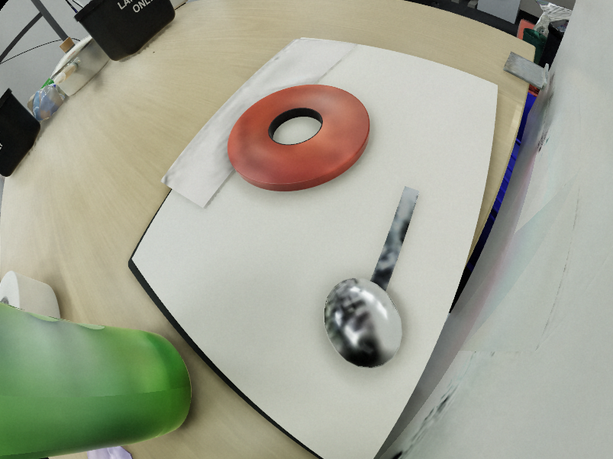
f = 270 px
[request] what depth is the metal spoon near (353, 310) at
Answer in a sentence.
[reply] In this image, the depth of the metal spoon near (353, 310) is roughly 0.110 m.
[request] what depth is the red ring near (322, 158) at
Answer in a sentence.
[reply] In this image, the depth of the red ring near (322, 158) is roughly 0.154 m.
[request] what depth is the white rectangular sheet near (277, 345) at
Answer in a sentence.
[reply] In this image, the depth of the white rectangular sheet near (277, 345) is roughly 0.125 m.
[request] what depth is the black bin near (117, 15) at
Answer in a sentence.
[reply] In this image, the depth of the black bin near (117, 15) is roughly 0.303 m.
